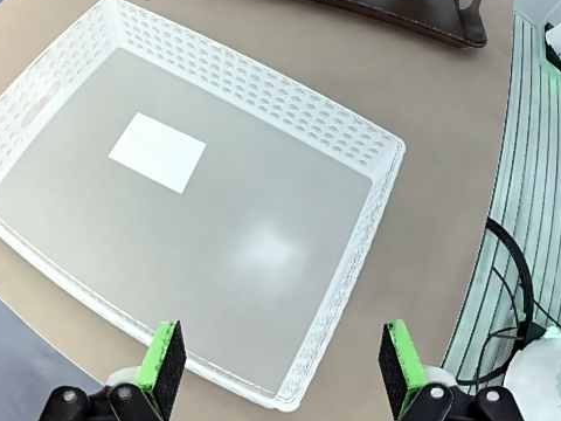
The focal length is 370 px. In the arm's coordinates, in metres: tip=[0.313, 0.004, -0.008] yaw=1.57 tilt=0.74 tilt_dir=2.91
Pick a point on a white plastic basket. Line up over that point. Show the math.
White plastic basket: pixel (124, 206)
Going straight down, the gripper lands at: (267, 326)
Offset right in the picture ≈ -0.083 m
Offset up in the picture ≈ 0.062 m
Picture right, in the arm's axes = (cos(yaw), sin(yaw)) = (cos(1.57), sin(1.57)) = (0.001, 1.000)
Picture up, in the arm's axes = (-sin(yaw), cos(yaw)) = (-1.000, 0.001)
Move = offset right × picture right + offset up × picture up = -0.083 × (0.001, 1.000) + 0.062 × (-1.000, 0.001) = (-0.062, -0.083) m
Target = tip + move = (0.313, 0.004) + (-0.062, -0.083) = (0.251, -0.079) m
Distance to move = √((-0.062)² + (-0.083)²) = 0.104 m
Lined up to begin with (within 0.02 m)? 0.104 ≥ 0.02, so no
